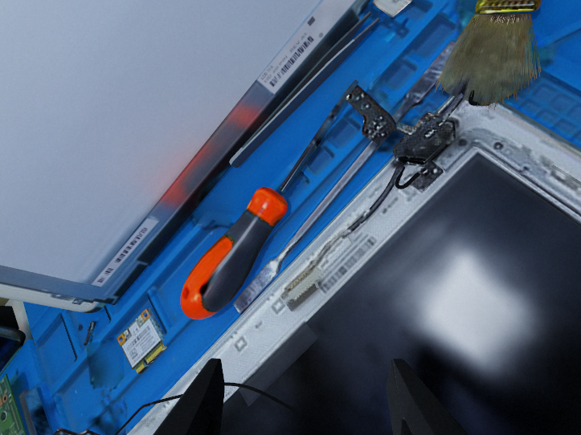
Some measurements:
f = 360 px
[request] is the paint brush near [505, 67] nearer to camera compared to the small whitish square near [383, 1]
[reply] Yep
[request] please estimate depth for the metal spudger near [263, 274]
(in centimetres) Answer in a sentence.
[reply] The distance between the lens and the metal spudger near [263, 274] is 18.9 centimetres.
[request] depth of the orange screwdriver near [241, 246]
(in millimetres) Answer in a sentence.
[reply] The estimated depth of the orange screwdriver near [241, 246] from the camera is 179 millimetres.
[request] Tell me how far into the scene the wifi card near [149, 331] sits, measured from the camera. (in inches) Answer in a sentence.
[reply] The camera sees the wifi card near [149, 331] at a depth of 8.6 inches.
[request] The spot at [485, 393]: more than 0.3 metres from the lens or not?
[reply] Nope
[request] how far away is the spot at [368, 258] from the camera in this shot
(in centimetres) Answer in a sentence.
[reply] The spot at [368, 258] is at a depth of 16.4 centimetres.
